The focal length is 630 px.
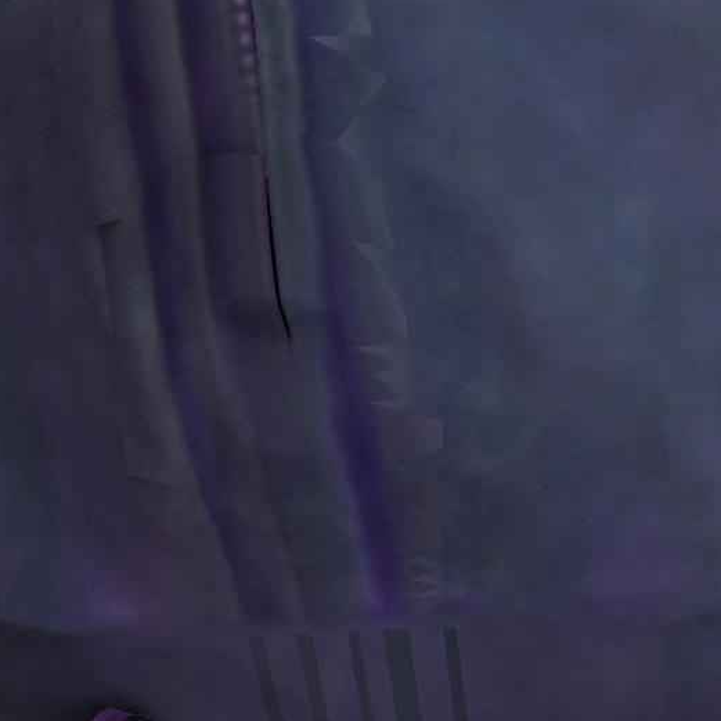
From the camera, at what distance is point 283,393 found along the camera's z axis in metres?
0.06

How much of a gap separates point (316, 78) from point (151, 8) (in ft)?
0.05

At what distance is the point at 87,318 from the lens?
6.4cm

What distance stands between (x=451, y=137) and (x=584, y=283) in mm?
17

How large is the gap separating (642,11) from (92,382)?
6.7cm

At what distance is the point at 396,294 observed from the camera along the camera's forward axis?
0.168 feet

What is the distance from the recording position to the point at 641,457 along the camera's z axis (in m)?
0.06

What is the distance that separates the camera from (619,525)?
0.183 feet

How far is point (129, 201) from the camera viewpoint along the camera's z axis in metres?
0.05

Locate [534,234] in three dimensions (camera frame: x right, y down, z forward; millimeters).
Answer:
(15, -11, 51)

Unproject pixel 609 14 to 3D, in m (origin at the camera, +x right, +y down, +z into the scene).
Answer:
(0.020, -0.030, 0.045)

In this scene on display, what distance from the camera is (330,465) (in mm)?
58

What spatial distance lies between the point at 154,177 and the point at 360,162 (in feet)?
0.06

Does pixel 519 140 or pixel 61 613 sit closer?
pixel 519 140

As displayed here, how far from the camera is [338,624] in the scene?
0.07 metres

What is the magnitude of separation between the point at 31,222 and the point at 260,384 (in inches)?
1.34

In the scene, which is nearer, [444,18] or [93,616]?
[444,18]

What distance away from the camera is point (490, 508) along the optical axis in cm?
5.9

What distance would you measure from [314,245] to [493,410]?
0.02 meters

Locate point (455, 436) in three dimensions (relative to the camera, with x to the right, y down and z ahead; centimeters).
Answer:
(0.9, 0.7, 5.7)

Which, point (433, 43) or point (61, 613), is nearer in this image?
point (433, 43)
